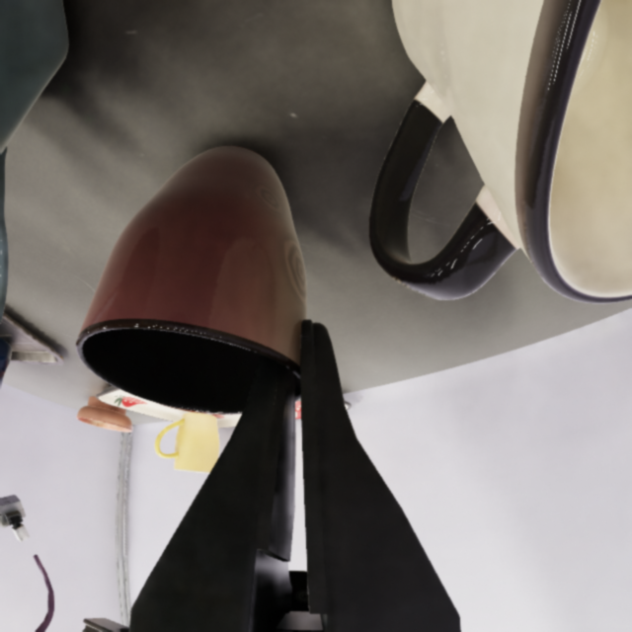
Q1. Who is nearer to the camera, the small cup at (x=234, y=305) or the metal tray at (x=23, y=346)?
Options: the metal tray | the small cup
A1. the small cup

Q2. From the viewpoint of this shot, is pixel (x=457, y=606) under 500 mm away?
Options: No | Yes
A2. Yes

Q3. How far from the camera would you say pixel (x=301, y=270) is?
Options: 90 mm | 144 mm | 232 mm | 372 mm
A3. 90 mm

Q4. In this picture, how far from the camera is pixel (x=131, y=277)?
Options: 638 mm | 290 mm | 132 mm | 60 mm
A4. 60 mm

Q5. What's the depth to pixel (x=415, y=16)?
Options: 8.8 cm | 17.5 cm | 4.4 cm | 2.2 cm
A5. 4.4 cm

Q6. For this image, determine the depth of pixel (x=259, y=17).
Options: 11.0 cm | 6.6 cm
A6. 6.6 cm

